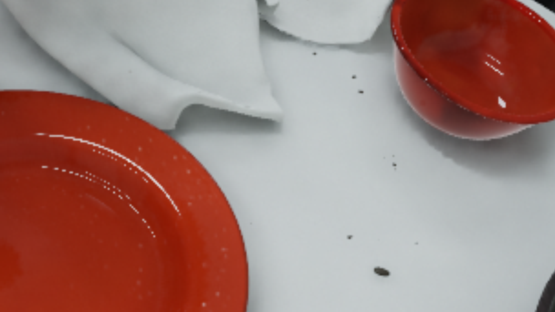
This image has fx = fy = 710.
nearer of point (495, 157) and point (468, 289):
Point (468, 289)
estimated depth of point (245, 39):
0.565 m
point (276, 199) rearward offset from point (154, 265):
0.072 m
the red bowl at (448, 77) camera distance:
0.641 m
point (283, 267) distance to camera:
0.476 m
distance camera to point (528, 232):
0.555 m
